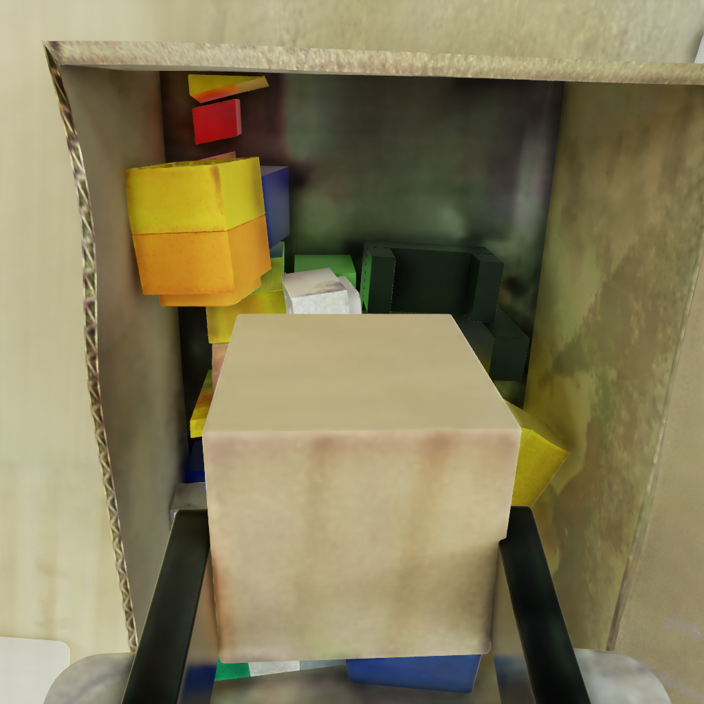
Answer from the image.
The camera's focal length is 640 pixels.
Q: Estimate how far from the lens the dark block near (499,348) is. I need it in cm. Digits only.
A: 24.0
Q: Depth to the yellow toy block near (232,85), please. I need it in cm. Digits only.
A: 22.0
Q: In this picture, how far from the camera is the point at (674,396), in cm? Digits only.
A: 17.8
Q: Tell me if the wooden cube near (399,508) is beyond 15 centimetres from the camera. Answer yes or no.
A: no
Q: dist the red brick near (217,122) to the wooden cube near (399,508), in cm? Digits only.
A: 17.1
